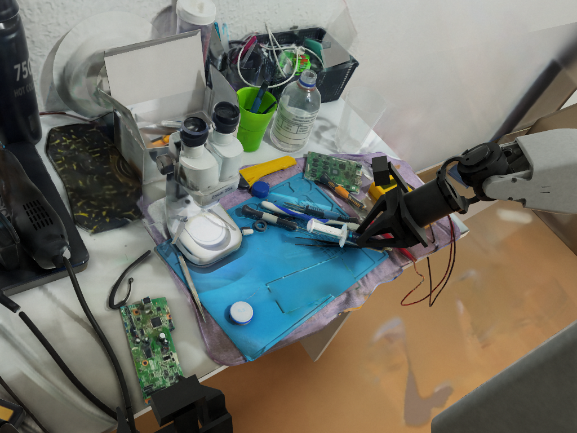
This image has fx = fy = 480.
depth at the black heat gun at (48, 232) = 0.63 m
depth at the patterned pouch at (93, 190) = 0.78 m
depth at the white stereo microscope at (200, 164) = 0.62 m
